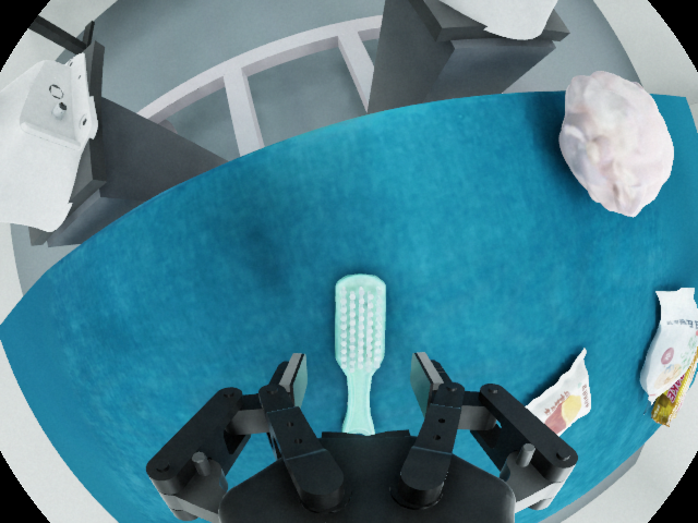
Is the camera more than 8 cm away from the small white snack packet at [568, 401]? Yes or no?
yes

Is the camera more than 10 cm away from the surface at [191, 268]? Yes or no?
yes

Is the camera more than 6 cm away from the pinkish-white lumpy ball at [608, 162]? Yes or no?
yes

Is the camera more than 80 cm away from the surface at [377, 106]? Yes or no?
no

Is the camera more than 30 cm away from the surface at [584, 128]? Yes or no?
no

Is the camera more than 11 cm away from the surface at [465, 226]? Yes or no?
yes

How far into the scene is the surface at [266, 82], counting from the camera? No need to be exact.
84 cm

